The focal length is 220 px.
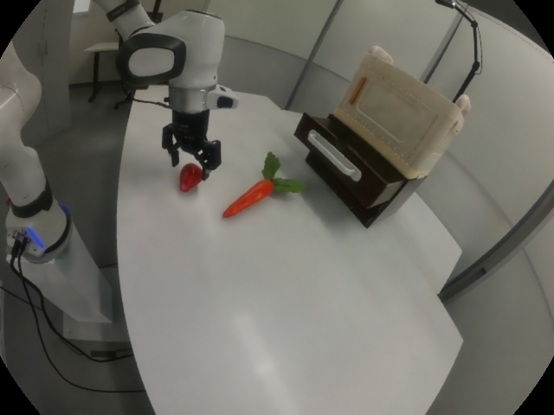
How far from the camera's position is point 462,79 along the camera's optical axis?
749 mm

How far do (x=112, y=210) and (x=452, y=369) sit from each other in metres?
2.20

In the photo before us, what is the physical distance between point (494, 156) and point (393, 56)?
89.2cm

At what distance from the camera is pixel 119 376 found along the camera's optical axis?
57.2cm

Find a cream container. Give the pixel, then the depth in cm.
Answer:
(408,140), 49.1 cm

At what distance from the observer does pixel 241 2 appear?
1031mm

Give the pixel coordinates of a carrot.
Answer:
(242, 202)

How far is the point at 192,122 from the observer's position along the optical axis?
0.35 meters

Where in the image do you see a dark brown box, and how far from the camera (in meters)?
(377, 193), 0.470 meters

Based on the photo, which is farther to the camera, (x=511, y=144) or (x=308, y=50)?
(x=308, y=50)

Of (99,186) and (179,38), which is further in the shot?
(99,186)

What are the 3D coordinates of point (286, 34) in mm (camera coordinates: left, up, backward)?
(-80, 1403, -1359)

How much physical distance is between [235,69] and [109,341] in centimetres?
195.9

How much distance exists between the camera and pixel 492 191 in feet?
2.46

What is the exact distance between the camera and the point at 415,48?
2.985ft

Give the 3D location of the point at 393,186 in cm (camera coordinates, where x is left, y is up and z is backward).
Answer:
(-29.4, 5.4, -49.1)

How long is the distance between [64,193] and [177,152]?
140.9 centimetres

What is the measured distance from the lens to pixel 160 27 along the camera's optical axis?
20.7cm

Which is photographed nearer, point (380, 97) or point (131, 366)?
point (380, 97)

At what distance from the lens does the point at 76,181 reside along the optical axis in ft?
3.71
